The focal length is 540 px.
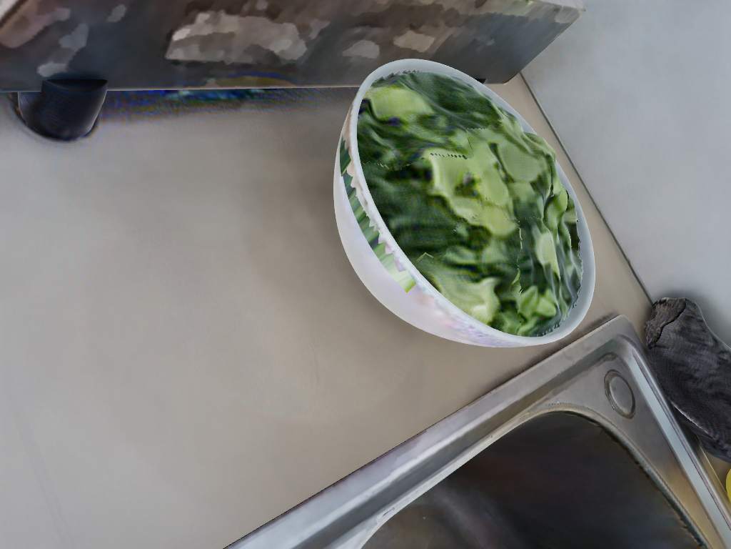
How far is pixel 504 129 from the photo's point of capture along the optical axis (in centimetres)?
24.8

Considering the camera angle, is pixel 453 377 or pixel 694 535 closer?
pixel 453 377

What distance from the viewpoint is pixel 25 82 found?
198mm

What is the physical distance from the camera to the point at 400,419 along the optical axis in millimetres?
269

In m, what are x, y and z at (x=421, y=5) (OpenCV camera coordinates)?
(0.028, -0.136, 0.270)

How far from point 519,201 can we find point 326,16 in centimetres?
12.1

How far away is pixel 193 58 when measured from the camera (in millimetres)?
228

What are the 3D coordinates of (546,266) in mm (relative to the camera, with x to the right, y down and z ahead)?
(82, -4, 243)

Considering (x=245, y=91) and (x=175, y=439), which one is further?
(x=245, y=91)

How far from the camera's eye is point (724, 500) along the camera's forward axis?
0.398 metres

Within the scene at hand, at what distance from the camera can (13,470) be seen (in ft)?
0.577

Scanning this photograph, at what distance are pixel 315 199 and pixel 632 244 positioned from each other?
31.8 cm

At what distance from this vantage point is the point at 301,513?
0.221m

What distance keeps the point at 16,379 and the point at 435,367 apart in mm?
195

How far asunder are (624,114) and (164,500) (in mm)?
450

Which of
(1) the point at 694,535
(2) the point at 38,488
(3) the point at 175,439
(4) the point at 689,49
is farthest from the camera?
(4) the point at 689,49

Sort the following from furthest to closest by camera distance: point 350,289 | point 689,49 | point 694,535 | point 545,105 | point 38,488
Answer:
point 545,105 > point 689,49 > point 694,535 > point 350,289 > point 38,488

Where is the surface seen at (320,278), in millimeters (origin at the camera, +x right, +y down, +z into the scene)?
(-23, 2, 278)

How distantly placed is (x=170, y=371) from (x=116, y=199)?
0.080 metres

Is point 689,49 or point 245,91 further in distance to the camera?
point 689,49

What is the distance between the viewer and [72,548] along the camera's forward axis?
0.176 meters

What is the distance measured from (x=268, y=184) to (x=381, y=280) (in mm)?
95

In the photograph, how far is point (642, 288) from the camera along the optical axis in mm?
469
